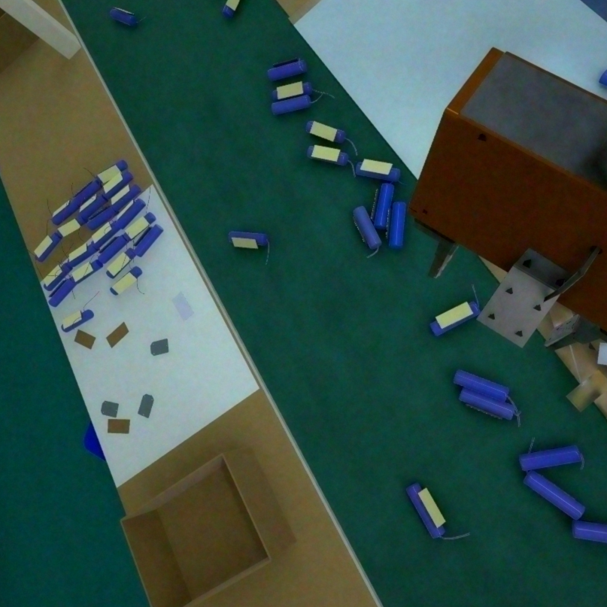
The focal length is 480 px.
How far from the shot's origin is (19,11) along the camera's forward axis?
917 mm

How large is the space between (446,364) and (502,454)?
0.428 ft

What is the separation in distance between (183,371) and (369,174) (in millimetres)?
437

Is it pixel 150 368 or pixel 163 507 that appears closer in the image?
pixel 163 507

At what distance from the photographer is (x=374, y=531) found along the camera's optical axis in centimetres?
64.5

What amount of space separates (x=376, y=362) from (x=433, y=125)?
14.08 inches

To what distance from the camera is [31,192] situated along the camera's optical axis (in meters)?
1.02

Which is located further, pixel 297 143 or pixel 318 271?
pixel 297 143

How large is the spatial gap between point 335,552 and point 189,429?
291 millimetres

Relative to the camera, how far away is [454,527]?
608 millimetres

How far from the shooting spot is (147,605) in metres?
1.64

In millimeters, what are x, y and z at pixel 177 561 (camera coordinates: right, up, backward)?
(-194, -398, -740)

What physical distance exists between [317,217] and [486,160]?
1.835 ft

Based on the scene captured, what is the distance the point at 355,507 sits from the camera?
0.66 m

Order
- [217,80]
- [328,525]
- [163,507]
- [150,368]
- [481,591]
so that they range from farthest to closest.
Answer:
[217,80] > [150,368] > [163,507] > [328,525] > [481,591]

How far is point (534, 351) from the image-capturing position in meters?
0.61

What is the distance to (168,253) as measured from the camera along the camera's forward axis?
84.8 centimetres

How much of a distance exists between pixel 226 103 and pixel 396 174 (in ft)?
1.20

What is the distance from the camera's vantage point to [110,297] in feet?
2.90

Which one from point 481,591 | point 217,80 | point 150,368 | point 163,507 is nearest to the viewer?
point 481,591

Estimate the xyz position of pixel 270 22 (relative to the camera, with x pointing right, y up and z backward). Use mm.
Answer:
(-59, 505, -854)

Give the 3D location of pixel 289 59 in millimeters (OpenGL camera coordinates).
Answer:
(-23, 425, -825)
